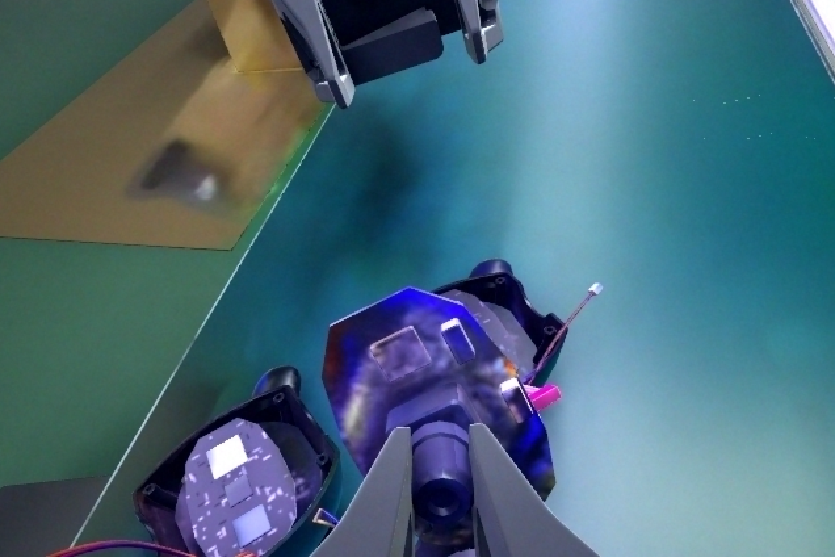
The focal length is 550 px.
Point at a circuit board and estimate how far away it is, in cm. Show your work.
Position in the image: (227, 507)
Opposite edges: (236, 417), (244, 552)
Size in pixels = √((244 − 236)² + (552 − 417)²) = 135 px
True size ≈ 6.0 cm
Depth = focal length × true size / size in pixels = 550 × 6.0 / 135 = 24.4 cm
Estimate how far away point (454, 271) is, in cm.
33.8
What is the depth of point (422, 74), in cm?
51.7
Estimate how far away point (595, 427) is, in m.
0.257
